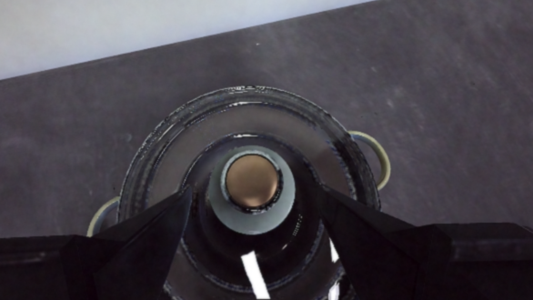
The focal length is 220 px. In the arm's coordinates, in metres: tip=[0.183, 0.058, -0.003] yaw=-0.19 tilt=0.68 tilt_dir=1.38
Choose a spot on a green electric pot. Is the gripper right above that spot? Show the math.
Green electric pot: at (386, 171)
Where the gripper would land: (253, 198)
Offset right in the picture ~ 0.140 m
Offset up in the picture ~ 0.032 m
Picture right, in the arm's axes = (cos(yaw), sin(yaw)) = (cos(-0.19), sin(-0.19)) = (0.982, -0.189)
Picture up, in the arm's axes = (-sin(yaw), cos(yaw)) = (0.189, 0.982)
Move = offset right * picture right + offset up * picture up = 0.140 * (0.982, -0.189) + 0.032 * (0.189, 0.982) = (0.144, 0.005) m
New position = tip + move = (0.183, 0.058) + (0.144, 0.005) = (0.327, 0.063) m
Distance to move = sqrt(0.144**2 + 0.005**2) = 0.144 m
Lined up (within 0.02 m)? 0.144 >= 0.02, so no
